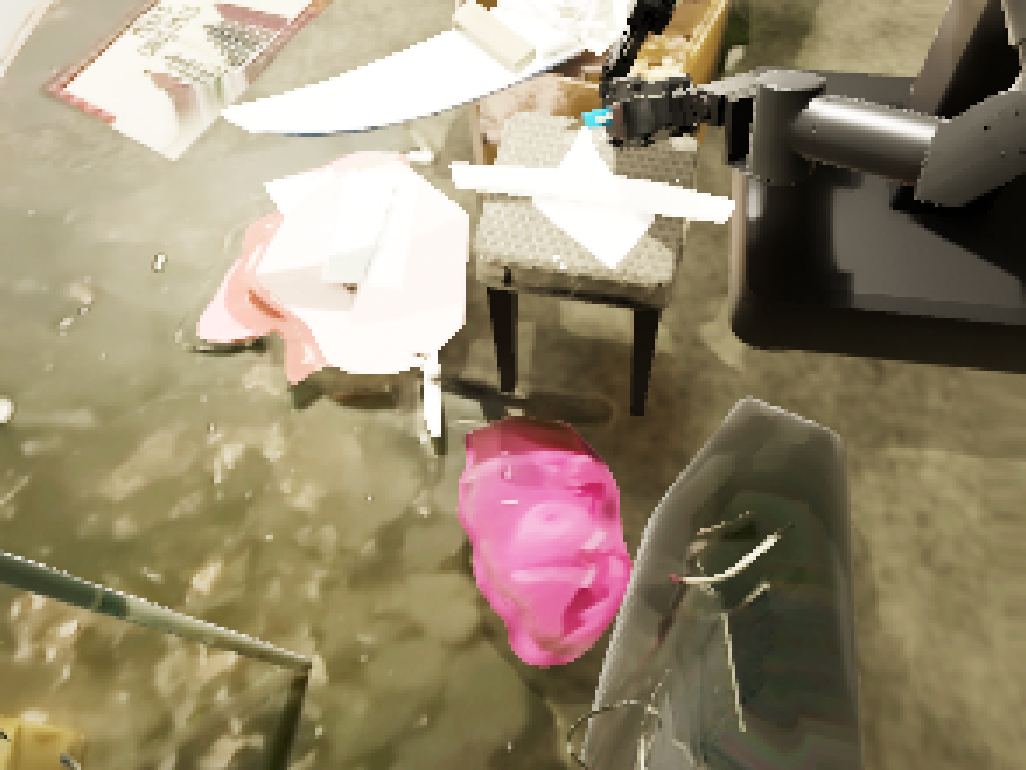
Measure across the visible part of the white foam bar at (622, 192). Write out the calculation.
Real size ≈ 43.0 cm
Endpoints: (452, 170), (734, 207)
Size in the image = √((734 − 452)² + (207 − 170)²) = 284 px
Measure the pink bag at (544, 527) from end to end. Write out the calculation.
Real size ≈ 40.5 cm
Endpoints: (515, 416), (578, 654)
Size in the image = √((578 − 515)² + (654 − 416)²) = 246 px
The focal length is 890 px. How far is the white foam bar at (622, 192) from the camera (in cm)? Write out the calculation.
Depth = focal length × real size ÷ size in the image = 890 × 43.0 ÷ 284 = 134.8 cm
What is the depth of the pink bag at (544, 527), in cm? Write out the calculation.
Depth = focal length × real size ÷ size in the image = 890 × 40.5 ÷ 246 = 146.5 cm
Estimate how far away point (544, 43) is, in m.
1.506
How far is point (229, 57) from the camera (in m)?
2.243
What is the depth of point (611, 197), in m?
1.328
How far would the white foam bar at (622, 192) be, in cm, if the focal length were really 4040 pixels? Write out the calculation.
Depth = focal length × real size ÷ size in the image = 4040 × 43.0 ÷ 284 = 611.7 cm
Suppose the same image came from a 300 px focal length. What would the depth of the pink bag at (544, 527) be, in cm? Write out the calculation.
Depth = focal length × real size ÷ size in the image = 300 × 40.5 ÷ 246 = 49.4 cm
